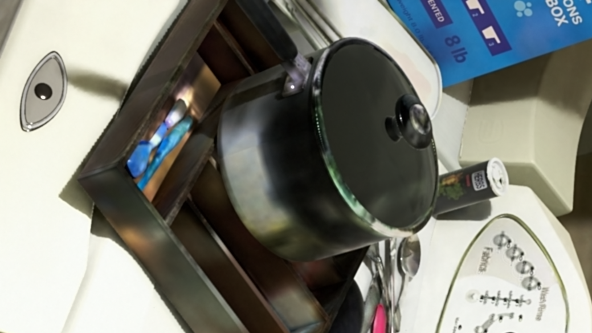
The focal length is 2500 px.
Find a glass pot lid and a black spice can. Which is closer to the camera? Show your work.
Glass pot lid: at (354, 124), depth ~ 224.3 cm
Black spice can: at (474, 189), depth ~ 266.2 cm
Depths: 224.3 < 266.2
Answer: glass pot lid
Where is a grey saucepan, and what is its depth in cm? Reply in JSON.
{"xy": [256, 111], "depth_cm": 226.7}
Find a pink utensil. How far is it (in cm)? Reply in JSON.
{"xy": [380, 312], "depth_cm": 256.5}
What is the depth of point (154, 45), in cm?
237.5
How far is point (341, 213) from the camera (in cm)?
224.8
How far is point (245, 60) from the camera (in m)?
2.44
